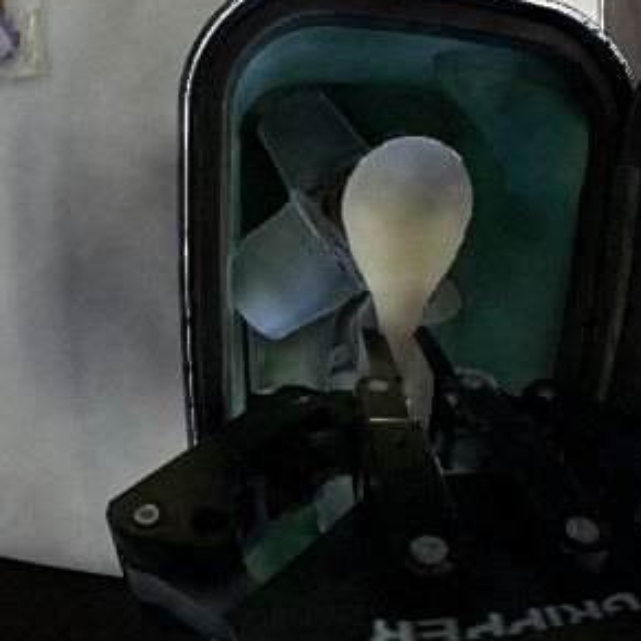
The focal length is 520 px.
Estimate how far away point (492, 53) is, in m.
0.136
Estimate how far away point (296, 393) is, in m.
0.120
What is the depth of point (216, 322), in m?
0.127
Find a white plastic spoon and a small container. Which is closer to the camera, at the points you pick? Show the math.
White plastic spoon: pixel (426, 214), depth ≈ 14.6 cm
Small container: pixel (283, 256), depth ≈ 19.1 cm
Comparison: 14.6 < 19.1
Closer to the camera: white plastic spoon
